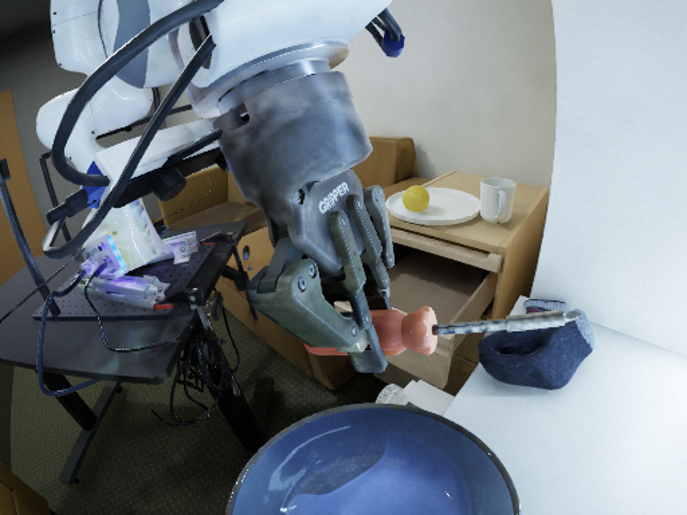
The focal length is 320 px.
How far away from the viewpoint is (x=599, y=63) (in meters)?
0.222

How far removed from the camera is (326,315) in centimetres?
14.3

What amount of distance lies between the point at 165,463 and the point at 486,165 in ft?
5.532

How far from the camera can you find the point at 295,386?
1.265 meters

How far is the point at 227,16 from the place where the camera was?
0.220 feet

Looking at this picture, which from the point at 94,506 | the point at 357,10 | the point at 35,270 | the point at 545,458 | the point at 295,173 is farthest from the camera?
the point at 94,506

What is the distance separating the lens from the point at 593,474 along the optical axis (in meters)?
0.177

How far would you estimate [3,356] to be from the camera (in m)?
0.404

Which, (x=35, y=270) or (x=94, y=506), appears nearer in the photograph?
(x=35, y=270)

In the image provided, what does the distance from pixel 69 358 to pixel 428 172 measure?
1.380m

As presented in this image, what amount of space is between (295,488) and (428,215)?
709 mm

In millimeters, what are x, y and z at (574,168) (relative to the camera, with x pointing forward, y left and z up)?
(295, -265, 102)

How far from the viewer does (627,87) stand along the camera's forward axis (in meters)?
0.211

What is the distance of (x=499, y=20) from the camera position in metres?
0.832

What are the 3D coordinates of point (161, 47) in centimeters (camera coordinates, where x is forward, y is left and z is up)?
(14.9, 11.3, 13.0)

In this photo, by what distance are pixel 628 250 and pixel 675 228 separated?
6.8 cm

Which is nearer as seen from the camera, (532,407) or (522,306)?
(532,407)
